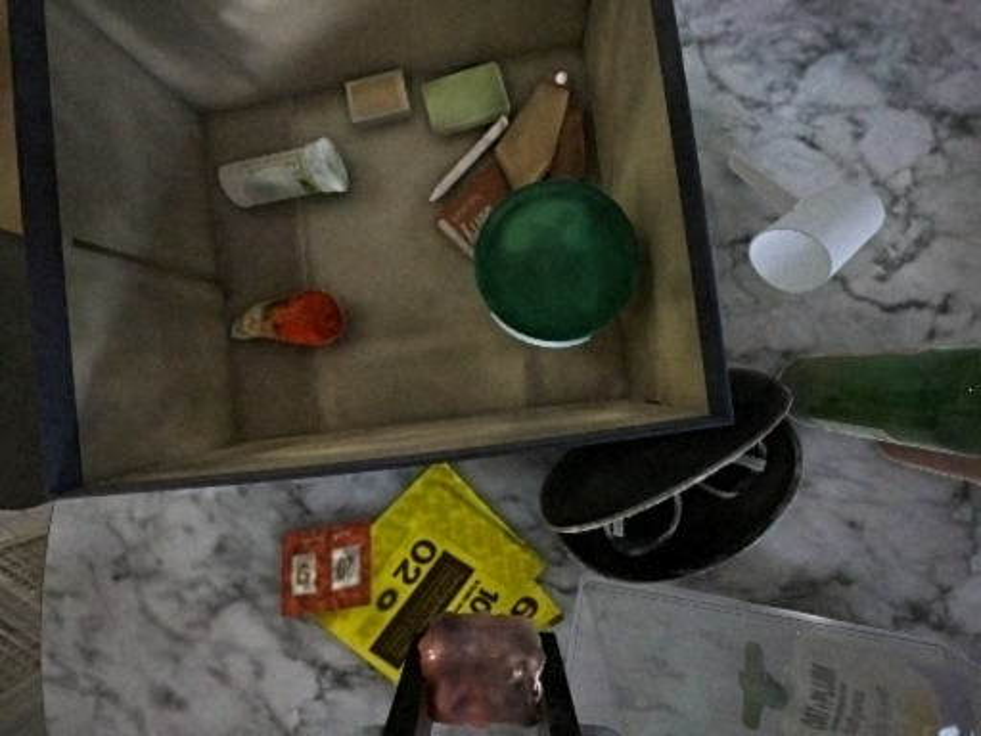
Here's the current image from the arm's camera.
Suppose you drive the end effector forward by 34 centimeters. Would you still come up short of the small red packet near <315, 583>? No
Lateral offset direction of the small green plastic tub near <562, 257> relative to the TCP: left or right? right
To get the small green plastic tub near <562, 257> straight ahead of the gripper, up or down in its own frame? up
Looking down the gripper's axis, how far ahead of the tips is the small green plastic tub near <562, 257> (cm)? 8.3
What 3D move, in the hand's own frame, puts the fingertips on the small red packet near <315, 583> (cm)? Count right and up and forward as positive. (-13.0, -7.2, 15.1)
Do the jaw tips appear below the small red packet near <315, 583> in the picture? Yes
